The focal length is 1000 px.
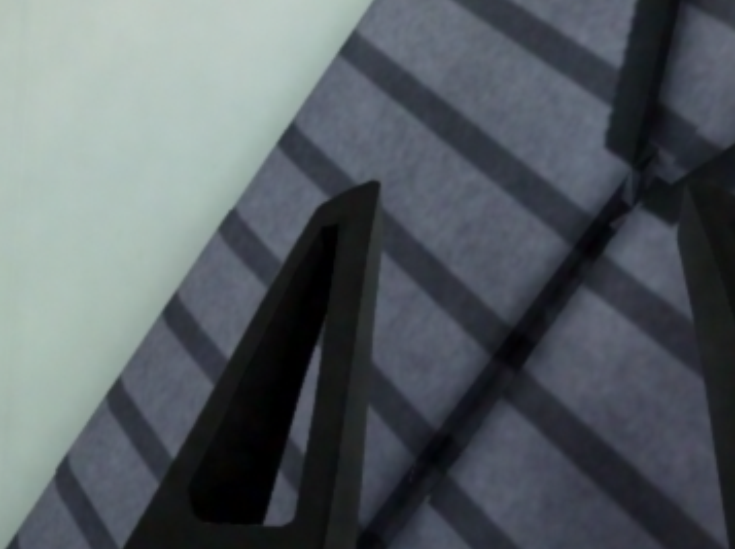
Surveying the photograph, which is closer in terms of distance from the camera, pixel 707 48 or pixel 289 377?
pixel 289 377

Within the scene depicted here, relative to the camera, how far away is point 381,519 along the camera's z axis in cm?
20.6

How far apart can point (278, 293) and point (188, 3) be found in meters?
0.199

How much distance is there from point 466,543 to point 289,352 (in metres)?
0.098

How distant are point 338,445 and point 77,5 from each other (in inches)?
10.32

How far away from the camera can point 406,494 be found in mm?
207

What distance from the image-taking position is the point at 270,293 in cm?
10.4

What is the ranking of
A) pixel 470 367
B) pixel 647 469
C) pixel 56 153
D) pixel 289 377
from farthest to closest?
pixel 56 153 > pixel 470 367 > pixel 647 469 > pixel 289 377

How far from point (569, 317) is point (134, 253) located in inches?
5.33

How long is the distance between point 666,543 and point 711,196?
0.255ft

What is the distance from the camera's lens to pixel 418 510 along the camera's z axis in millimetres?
199

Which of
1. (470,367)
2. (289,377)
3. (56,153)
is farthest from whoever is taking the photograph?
(56,153)

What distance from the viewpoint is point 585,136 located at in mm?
190

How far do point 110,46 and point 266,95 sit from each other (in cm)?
6.9

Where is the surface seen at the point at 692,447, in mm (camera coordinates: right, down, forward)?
(55, 29, 169)

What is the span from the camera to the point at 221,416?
0.292 ft

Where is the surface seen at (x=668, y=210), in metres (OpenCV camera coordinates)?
(0.055, -0.012, 0.178)

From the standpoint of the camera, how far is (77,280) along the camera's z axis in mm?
288

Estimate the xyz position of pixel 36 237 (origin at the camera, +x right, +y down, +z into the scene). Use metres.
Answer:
(-0.098, -0.011, 0.303)

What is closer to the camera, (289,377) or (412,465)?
(289,377)

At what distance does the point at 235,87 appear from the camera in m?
0.264

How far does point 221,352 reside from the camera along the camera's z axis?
0.238m
